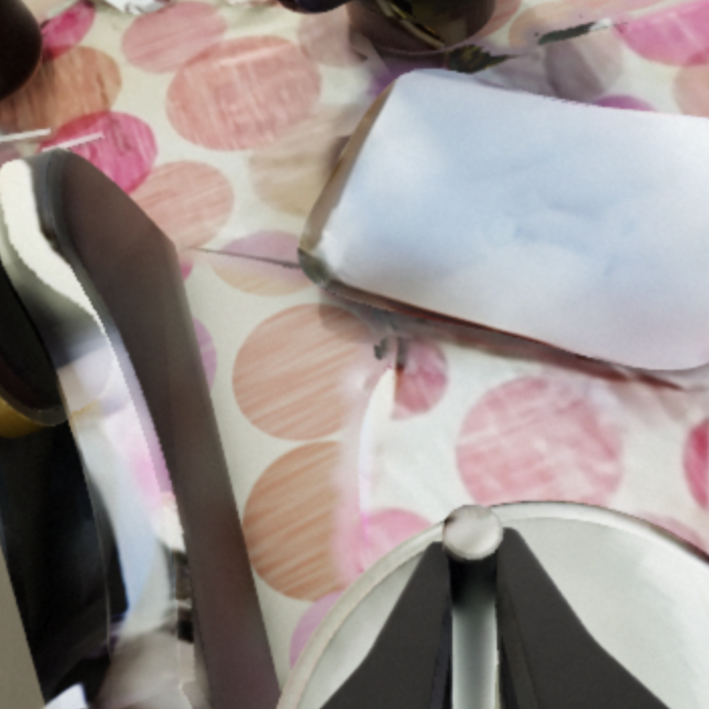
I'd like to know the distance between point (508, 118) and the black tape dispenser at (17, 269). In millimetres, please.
202 millimetres

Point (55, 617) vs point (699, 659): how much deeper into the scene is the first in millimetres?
100 millimetres

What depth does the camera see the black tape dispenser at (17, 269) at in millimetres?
231 millimetres

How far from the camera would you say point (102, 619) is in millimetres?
226 millimetres

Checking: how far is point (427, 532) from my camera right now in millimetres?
121 millimetres

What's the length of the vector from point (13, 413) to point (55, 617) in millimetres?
62 millimetres

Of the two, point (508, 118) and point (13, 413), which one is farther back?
point (508, 118)

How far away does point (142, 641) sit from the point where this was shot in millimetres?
208 millimetres

